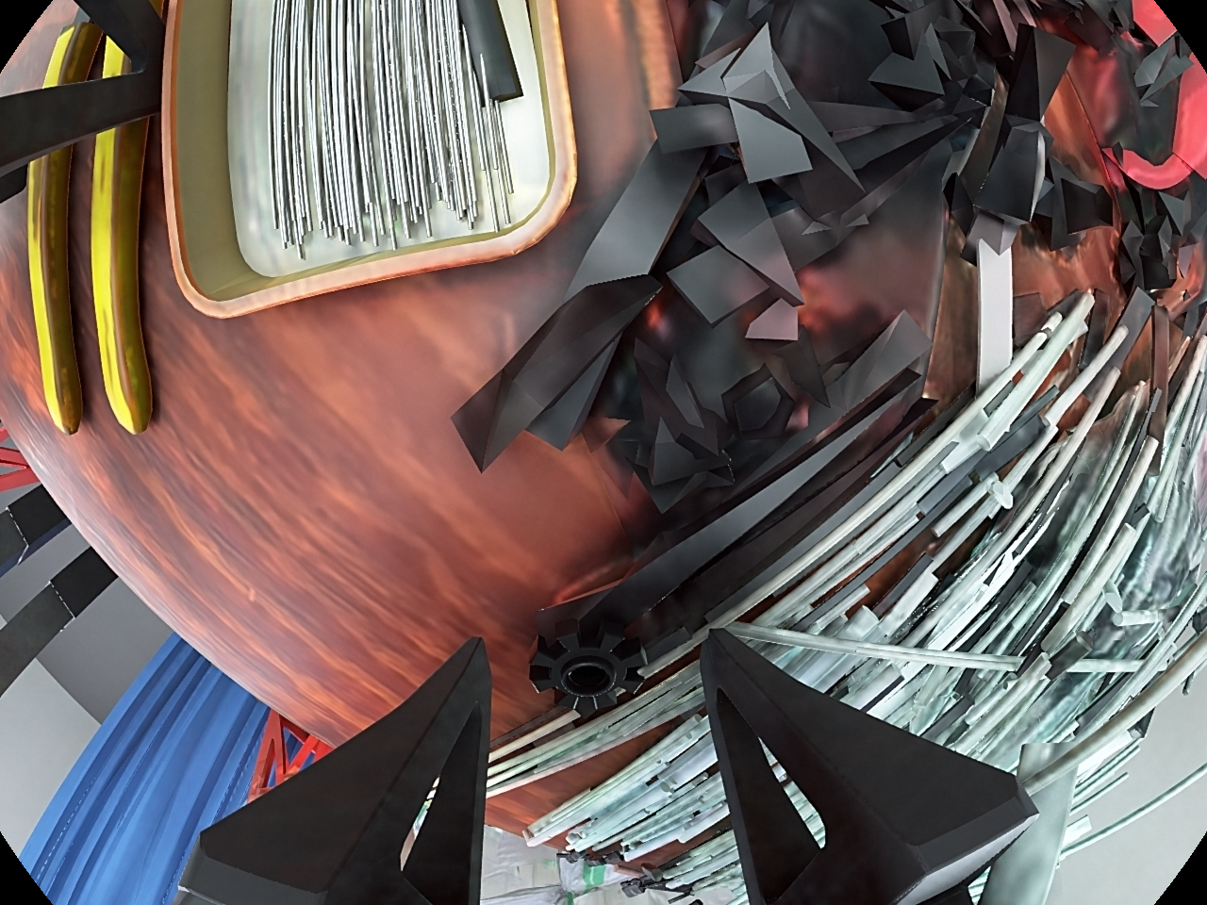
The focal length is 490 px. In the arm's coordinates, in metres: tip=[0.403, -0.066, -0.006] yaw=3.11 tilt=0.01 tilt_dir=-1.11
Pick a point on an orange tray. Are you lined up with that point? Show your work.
Orange tray: pixel (406, 148)
Spot straight below the gripper: (592, 618)
Offset right in the picture ≈ -0.029 m
Offset up in the picture ≈ 0.105 m
Picture right, in the arm's axes = (cos(yaw), sin(yaw)) = (cos(3.11), sin(3.11)) = (-1.000, 0.032)
Picture up, in the arm's axes = (-sin(yaw), cos(yaw)) = (-0.032, -1.000)
Move = offset right · picture right + offset up · picture up = -0.029 · (-1.000, 0.032) + 0.105 · (-0.032, -1.000) = (0.026, -0.106) m
Goal = tip + move = (0.403, -0.066) + (0.026, -0.106) = (0.429, -0.172) m
Length of the move = √(0.026² + (-0.106)²) = 0.109 m
Lined up (within 0.02 m)? 0.109 ≥ 0.02, so no
